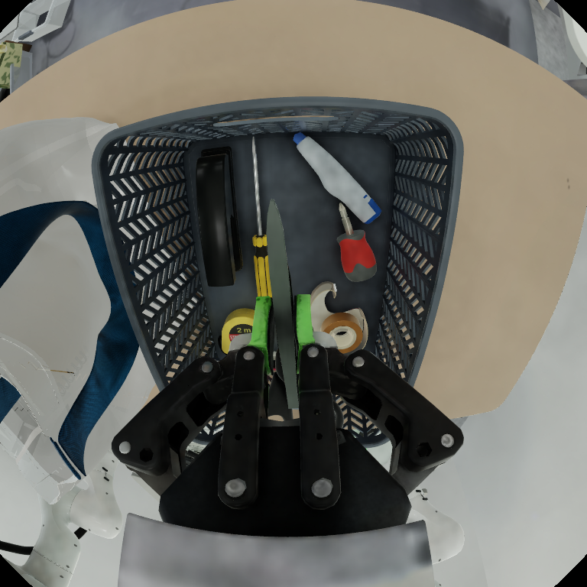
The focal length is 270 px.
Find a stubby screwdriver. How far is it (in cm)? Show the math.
Location: (349, 242)
Opposite edges: (339, 204), (364, 280)
Span in pixels = √((364 - 339)² + (280 - 204)²) = 80 px
Actual span ≈ 7.6 cm
Depth = focal length · actual span / span in pixels = 270 · 7.6 / 80 = 25.6 cm
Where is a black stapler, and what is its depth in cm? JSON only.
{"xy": [220, 245], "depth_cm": 22.8}
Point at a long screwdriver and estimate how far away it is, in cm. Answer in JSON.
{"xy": [264, 276], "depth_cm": 27.4}
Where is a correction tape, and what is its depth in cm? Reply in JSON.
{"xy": [329, 171], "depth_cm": 22.3}
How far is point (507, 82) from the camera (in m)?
0.169
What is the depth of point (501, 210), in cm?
24.5
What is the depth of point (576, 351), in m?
0.869
